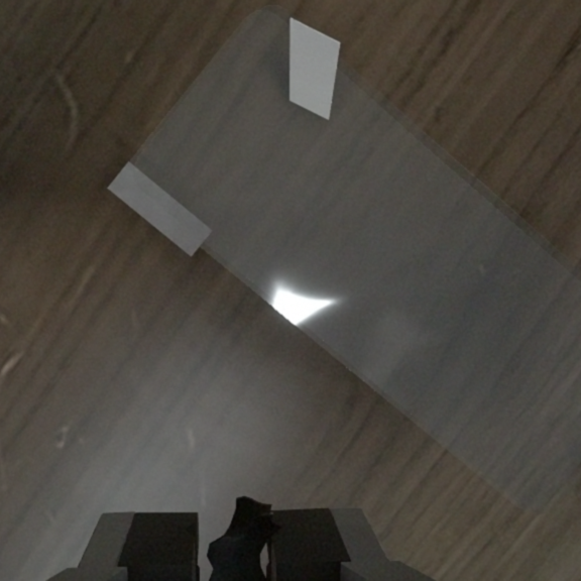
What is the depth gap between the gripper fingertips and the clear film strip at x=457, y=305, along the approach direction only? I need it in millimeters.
Approximately 65 millimeters.
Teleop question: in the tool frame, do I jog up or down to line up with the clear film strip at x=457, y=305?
Up.
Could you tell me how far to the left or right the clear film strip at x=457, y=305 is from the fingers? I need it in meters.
0.062 meters right.
